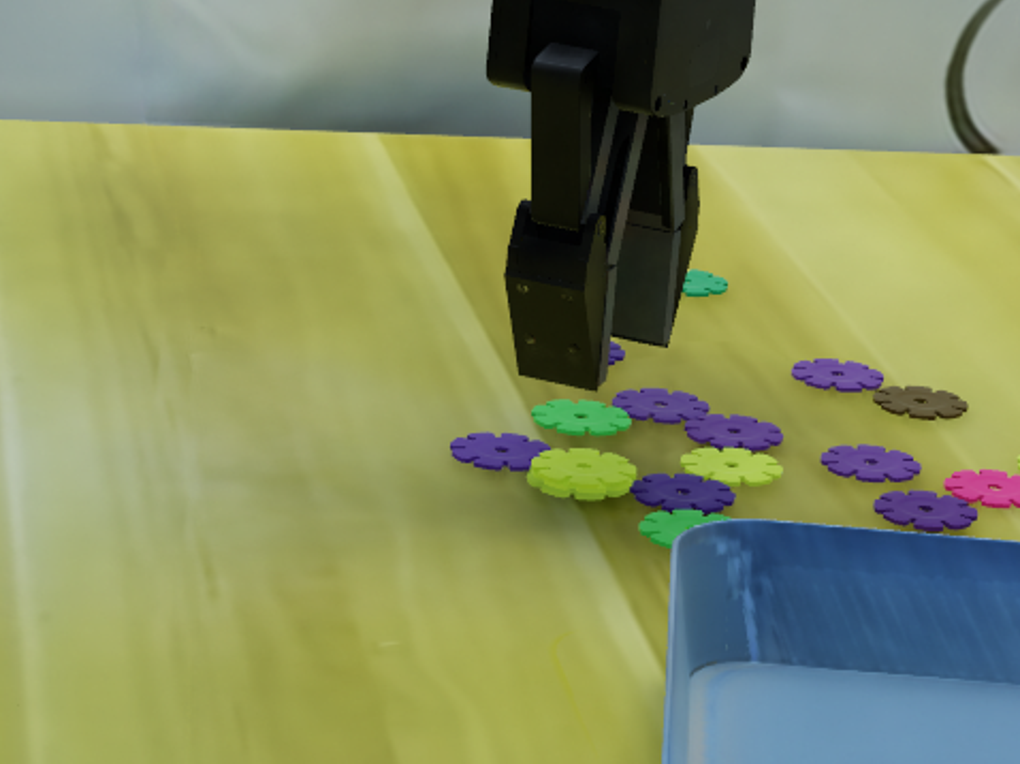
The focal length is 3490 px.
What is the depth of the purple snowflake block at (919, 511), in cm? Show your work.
Physical size: about 3.3 cm
Edge pixels: (874, 511), (976, 511)
Size in pixels = 976 - 874 = 102 px
Depth = focal length * physical size / size in pixels = 3490 * 3.3 / 102 = 112.9 cm
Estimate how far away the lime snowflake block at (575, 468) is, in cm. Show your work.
Physical size: about 3.2 cm
Edge pixels: (531, 468), (635, 468)
Size in pixels = 635 - 531 = 104 px
Depth = focal length * physical size / size in pixels = 3490 * 3.2 / 104 = 107.4 cm
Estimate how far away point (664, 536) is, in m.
1.041
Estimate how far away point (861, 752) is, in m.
0.902
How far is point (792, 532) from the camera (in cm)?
95.2
